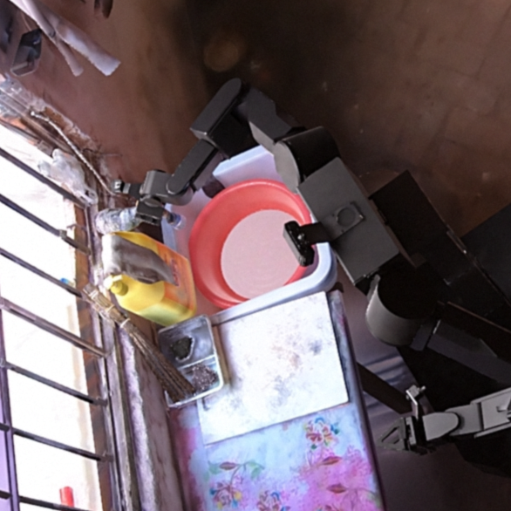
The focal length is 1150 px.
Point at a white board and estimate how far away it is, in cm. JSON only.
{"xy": [275, 344], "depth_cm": 287.5}
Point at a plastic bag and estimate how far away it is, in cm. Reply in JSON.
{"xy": [78, 181], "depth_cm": 299.7}
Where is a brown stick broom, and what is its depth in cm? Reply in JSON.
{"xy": [168, 372], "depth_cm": 287.4}
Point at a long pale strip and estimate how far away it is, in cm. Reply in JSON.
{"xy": [91, 50], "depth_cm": 291.6}
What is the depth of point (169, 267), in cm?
294.6
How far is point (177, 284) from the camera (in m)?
2.96
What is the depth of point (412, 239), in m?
2.37
